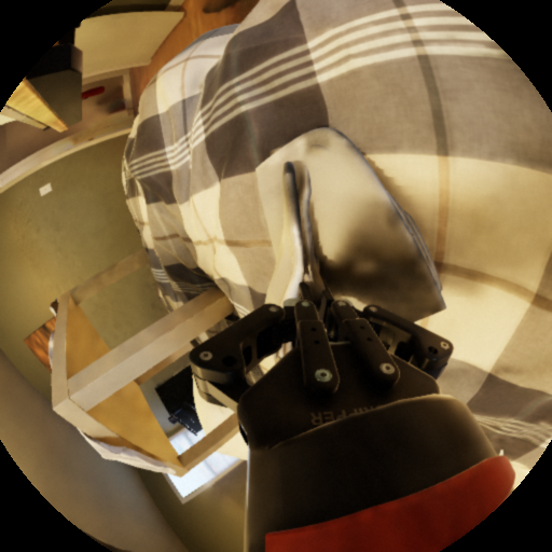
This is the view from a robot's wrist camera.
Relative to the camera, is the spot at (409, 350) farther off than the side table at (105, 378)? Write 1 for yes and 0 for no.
0
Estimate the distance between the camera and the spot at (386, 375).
67 mm
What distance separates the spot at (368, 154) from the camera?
115 mm
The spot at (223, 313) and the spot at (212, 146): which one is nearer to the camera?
the spot at (212, 146)
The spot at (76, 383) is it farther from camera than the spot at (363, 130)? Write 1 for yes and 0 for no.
1
